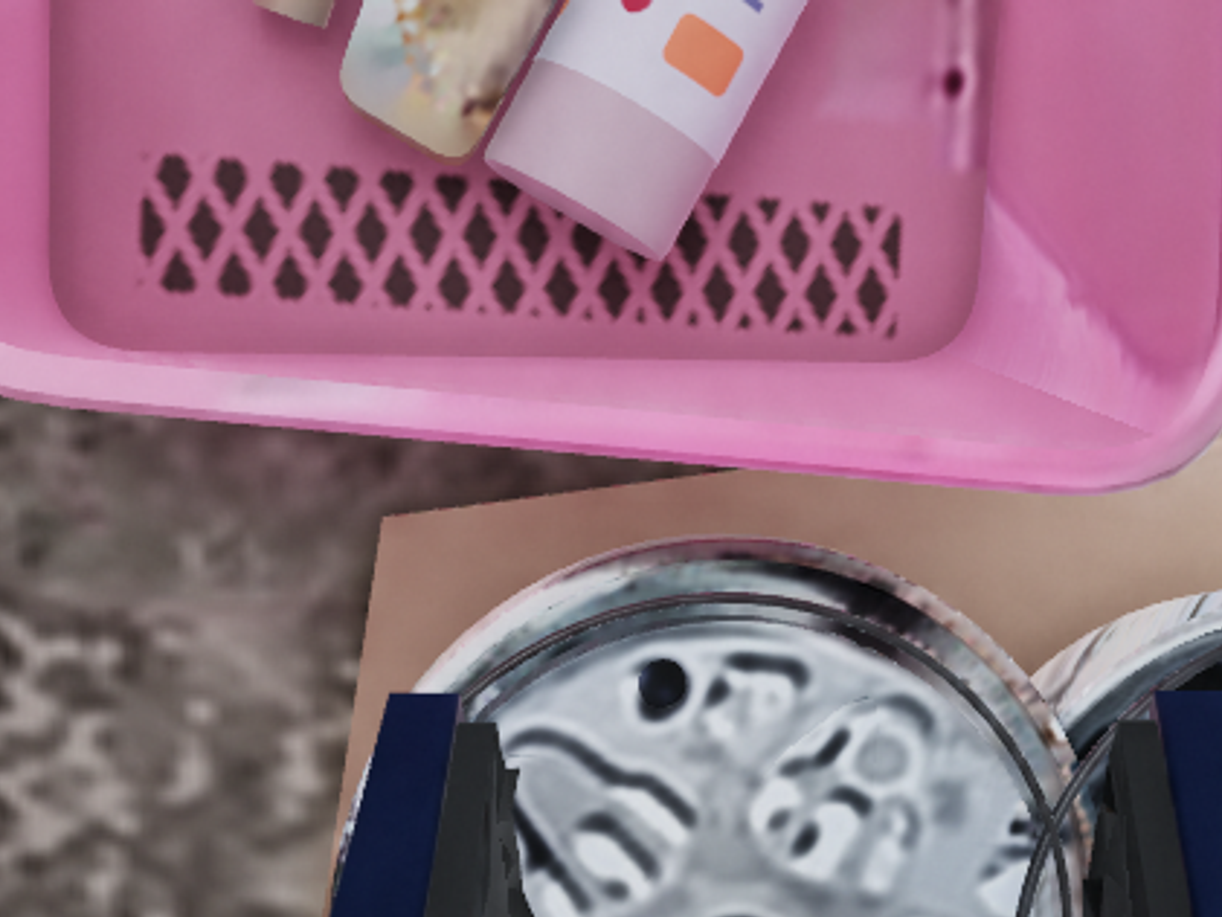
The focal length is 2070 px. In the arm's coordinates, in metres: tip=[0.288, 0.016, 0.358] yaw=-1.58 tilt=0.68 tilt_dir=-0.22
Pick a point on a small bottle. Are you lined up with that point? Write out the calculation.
Small bottle: pixel (573, 123)
Going straight down, the gripper lands at: (545, 520)
Error right in the picture ≈ 0.004 m
Error up in the picture ≈ 0.074 m
Picture right, in the arm's axes = (cos(yaw), sin(yaw)) = (cos(-1.58), sin(-1.58)) = (-0.009, -1.000)
Picture up, in the arm's axes = (-sin(yaw), cos(yaw)) = (1.000, -0.009)
Move = error right · picture right + error up · picture up = 0.004 · (-0.009, -1.000) + 0.074 · (1.000, -0.009) = (0.074, -0.005) m
New position = tip + move = (0.288, 0.016) + (0.074, -0.005) = (0.362, 0.011) m
Distance to move = √(0.074² + (-0.005)²) = 0.074 m
Lined up (within 0.02 m)? 0.074 ≥ 0.02, so no
